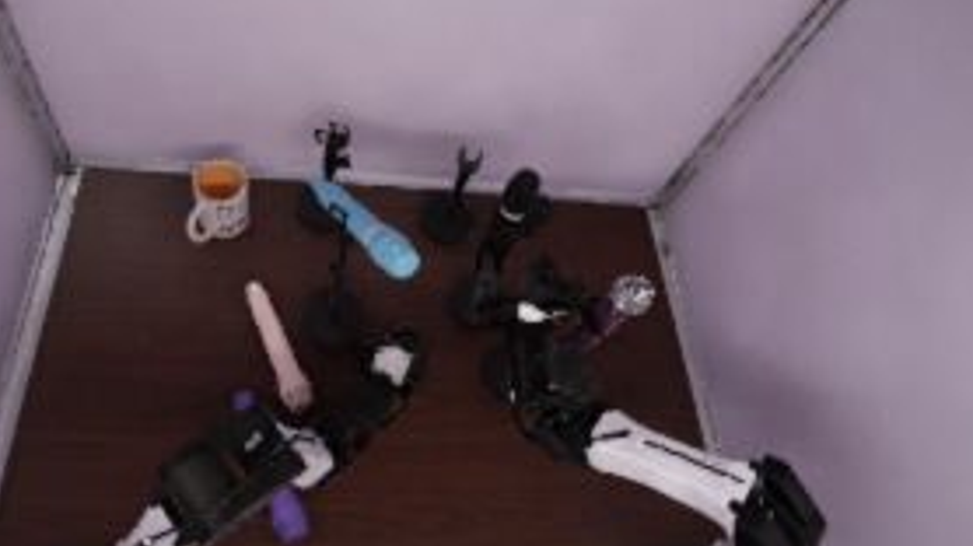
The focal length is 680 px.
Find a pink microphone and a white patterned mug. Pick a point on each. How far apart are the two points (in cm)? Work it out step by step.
Pink microphone: pixel (271, 330), depth: about 111.0 cm
White patterned mug: pixel (232, 218), depth: about 117.3 cm
Gap across the image: about 20.2 cm
Depth gap = 117.3 - 111.0 = 6.3 cm
Total distance = sqrt(gap across the image^2 + depth gap^2) = sqrt(20.2^2 + 6.3^2) = 21.2 cm
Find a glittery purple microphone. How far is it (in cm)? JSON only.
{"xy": [617, 309], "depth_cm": 87.5}
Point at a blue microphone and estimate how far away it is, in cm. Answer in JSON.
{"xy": [379, 239], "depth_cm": 81.7}
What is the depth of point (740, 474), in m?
0.714
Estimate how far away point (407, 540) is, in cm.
102.2
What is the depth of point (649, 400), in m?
1.224
